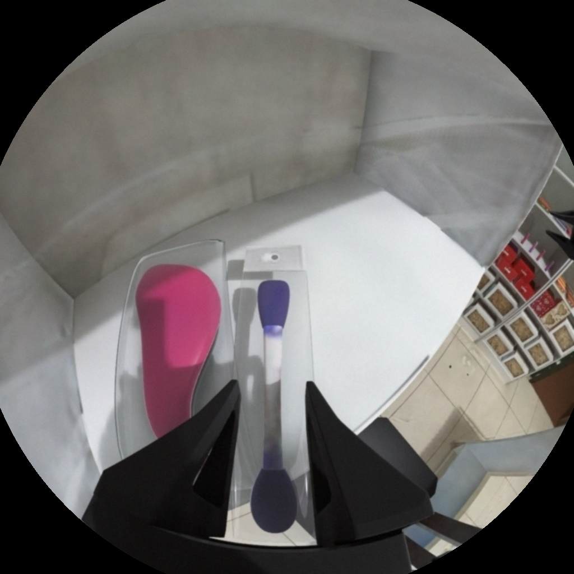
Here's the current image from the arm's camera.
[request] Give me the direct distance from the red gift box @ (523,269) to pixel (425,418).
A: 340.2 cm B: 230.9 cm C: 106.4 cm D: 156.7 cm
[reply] C
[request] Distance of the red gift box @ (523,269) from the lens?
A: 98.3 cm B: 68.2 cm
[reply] B
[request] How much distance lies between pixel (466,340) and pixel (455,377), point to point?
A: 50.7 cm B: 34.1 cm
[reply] B
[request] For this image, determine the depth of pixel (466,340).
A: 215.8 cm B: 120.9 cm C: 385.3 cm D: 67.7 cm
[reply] B
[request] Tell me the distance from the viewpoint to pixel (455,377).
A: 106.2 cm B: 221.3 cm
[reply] A
